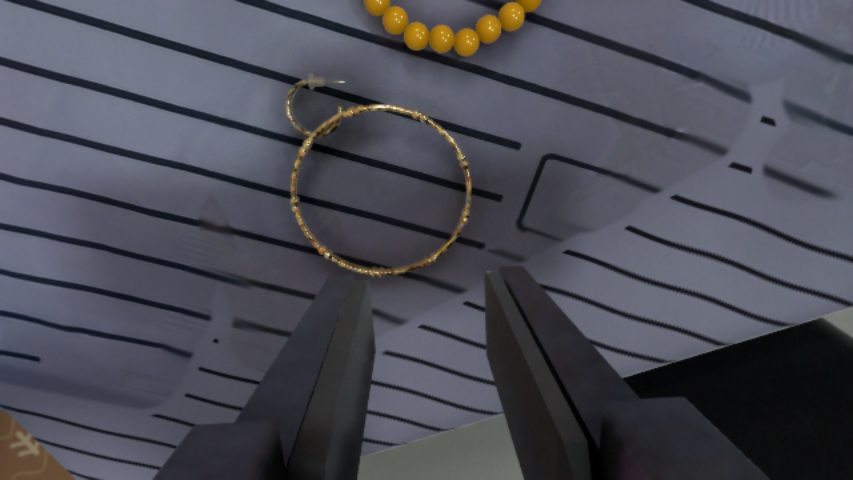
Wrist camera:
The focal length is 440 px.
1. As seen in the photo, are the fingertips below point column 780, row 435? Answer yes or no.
No.
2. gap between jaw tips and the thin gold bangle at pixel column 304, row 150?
About 3 inches.
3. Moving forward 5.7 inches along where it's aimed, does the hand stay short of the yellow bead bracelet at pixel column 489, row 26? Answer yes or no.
No.
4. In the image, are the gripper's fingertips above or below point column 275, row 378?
The gripper's fingertips appear above point column 275, row 378 in the image.
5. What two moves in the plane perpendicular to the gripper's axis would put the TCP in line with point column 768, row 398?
It's 7 inches to the right and 4 inches down.
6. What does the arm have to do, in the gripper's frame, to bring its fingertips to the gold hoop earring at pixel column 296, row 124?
Left: 2 inches, up: 1 inch, forward: 3 inches.
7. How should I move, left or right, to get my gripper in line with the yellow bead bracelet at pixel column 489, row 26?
Right.
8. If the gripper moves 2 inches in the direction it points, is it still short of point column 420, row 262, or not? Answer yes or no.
Yes.
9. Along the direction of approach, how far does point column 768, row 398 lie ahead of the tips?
About 5 inches.
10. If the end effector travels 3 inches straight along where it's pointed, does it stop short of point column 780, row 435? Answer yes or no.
Yes.
